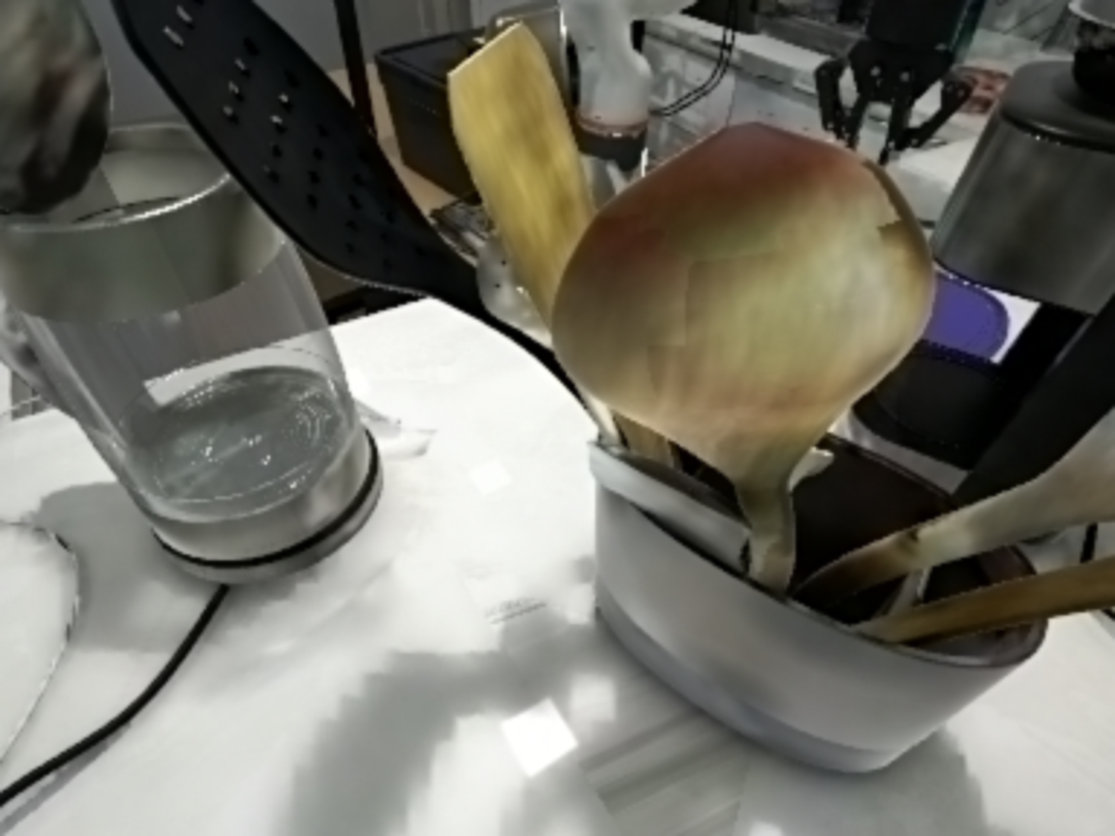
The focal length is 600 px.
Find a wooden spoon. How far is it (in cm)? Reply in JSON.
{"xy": [756, 227], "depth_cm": 11.0}
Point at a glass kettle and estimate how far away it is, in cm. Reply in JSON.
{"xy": [213, 364], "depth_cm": 28.7}
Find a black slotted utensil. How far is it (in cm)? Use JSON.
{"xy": [349, 236], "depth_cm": 18.6}
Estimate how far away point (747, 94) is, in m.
1.330
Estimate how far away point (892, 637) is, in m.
0.254
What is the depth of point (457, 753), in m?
0.324
